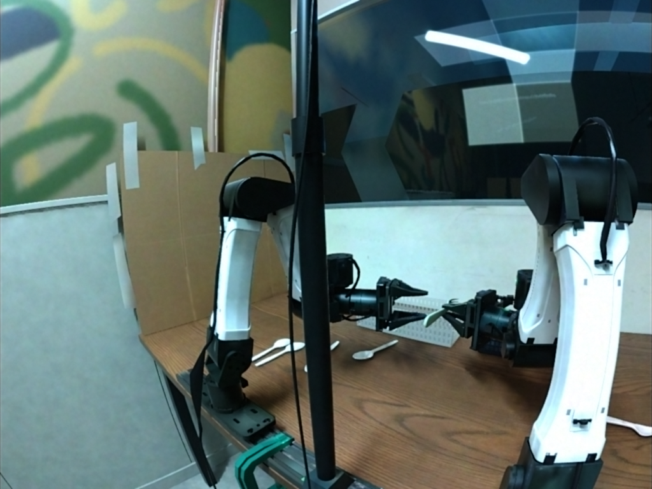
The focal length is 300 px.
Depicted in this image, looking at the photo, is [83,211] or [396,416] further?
[83,211]

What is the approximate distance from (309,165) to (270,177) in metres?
1.02

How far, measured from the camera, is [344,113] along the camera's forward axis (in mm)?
1177

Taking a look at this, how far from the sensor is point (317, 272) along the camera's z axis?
25.3 cm

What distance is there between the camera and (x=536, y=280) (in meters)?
0.29

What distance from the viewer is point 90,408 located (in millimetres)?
672

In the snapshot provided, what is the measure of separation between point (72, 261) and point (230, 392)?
674mm

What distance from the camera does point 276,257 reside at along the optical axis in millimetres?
1263

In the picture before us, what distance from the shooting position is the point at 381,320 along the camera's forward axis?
22.50 inches

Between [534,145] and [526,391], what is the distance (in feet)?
2.31

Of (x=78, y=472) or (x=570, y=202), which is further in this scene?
(x=78, y=472)

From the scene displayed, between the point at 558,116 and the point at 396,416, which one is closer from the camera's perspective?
the point at 396,416

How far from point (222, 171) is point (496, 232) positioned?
97.5 cm

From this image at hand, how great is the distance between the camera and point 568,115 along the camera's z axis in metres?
0.63

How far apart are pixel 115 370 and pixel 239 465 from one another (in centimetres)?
73.5

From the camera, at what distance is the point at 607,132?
14.4 cm

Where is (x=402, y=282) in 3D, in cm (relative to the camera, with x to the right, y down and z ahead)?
(15.6, 7.8, 59.4)

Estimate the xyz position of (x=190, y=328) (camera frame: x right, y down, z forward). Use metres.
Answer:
(-0.462, 0.286, 0.914)

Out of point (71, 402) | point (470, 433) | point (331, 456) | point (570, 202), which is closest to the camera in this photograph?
point (570, 202)

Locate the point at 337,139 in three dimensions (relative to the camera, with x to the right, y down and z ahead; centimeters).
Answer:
(4.8, -45.4, 122.4)

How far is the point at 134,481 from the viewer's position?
2.428ft

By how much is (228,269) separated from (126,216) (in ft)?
1.96

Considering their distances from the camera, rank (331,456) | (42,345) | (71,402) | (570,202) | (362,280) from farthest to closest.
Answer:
(362,280) → (71,402) → (42,345) → (331,456) → (570,202)
